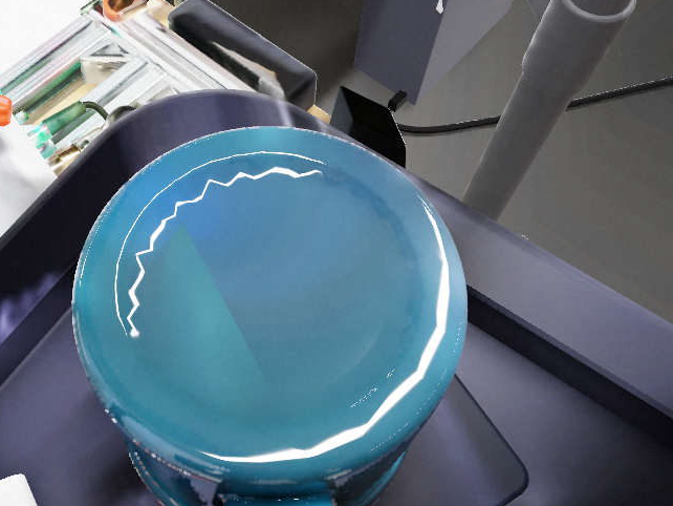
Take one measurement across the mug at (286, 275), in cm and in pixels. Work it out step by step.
Actual size: about 12.2 cm
Opposite edges: (162, 504), (358, 146)
Apparent size = sqrt((358 - 162)^2 + (504 - 146)^2) = 408 px
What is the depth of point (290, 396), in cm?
15.4
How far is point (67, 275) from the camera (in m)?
0.340
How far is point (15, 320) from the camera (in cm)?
32.8
